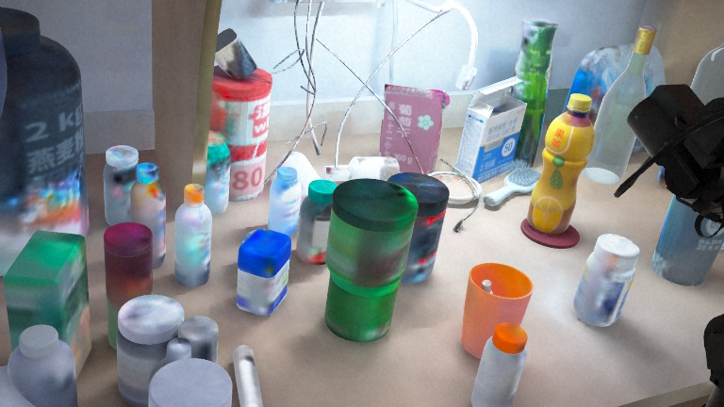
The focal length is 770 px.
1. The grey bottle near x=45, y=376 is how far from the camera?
66.3 centimeters.
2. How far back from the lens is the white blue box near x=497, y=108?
131.4 centimeters.
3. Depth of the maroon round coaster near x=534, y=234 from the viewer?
115.6 centimeters.
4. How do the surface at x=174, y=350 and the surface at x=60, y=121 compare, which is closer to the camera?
The surface at x=174, y=350.
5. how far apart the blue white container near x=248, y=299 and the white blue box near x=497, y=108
61.6 centimeters.
